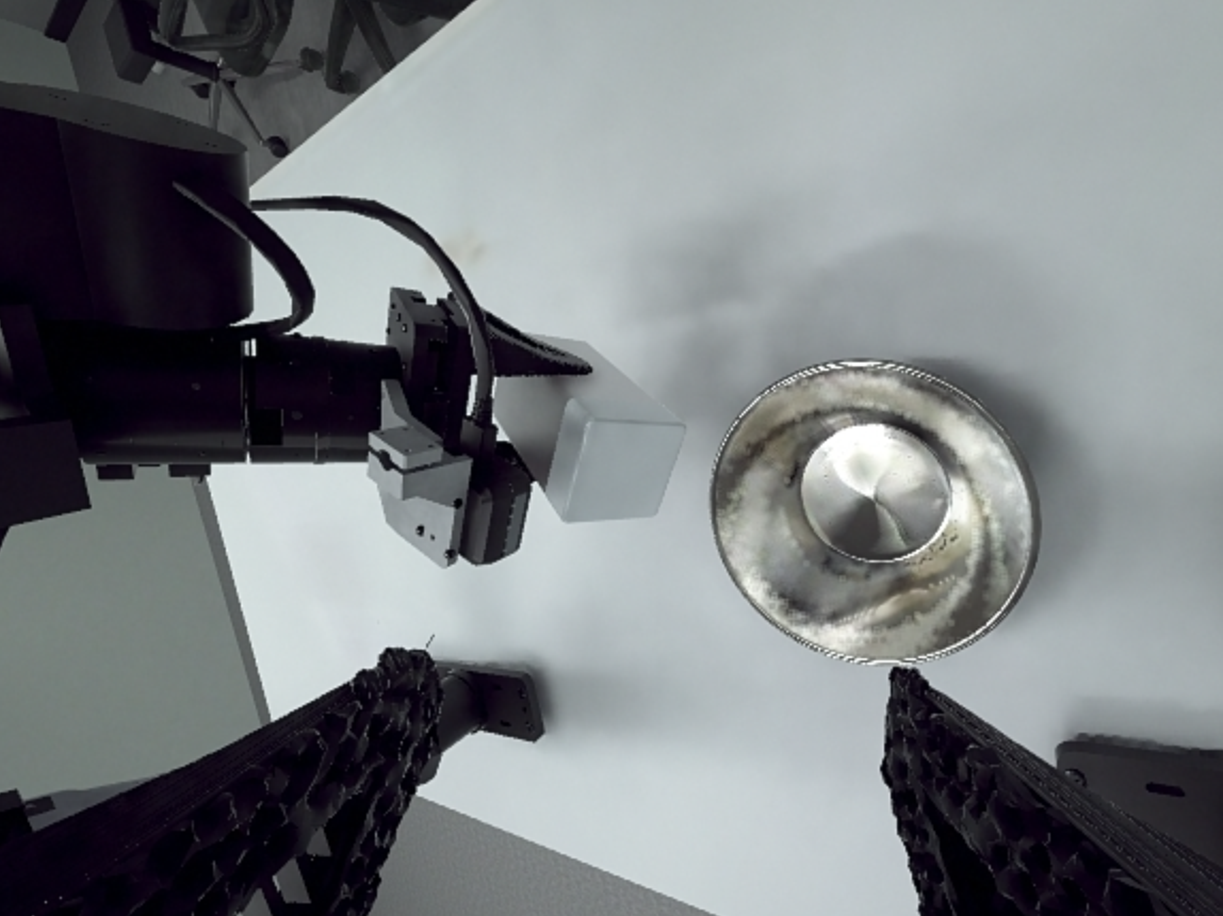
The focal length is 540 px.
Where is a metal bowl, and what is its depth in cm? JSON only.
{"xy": [825, 537], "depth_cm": 36.4}
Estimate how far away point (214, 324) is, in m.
0.19
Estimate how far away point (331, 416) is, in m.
0.23
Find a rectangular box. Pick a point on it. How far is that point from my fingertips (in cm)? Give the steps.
Where the fingertips would meet: pixel (657, 689), depth ≈ 9.4 cm
Rectangular box: pixel (601, 467), depth ≈ 26.3 cm
Ahead = object depth - fingertip depth = 26.3 - 9.4 = 16.9 cm
Right of the fingertips ≈ -2.9 cm
Down from the fingertips ≈ -4.0 cm
Total distance = √(ahead² + right² + down²) = √(16.9² + (-2.9)² + (-4.0)²) = 17.6 cm
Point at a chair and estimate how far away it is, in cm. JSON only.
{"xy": [233, 20], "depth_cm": 119.9}
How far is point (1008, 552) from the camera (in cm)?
27.4
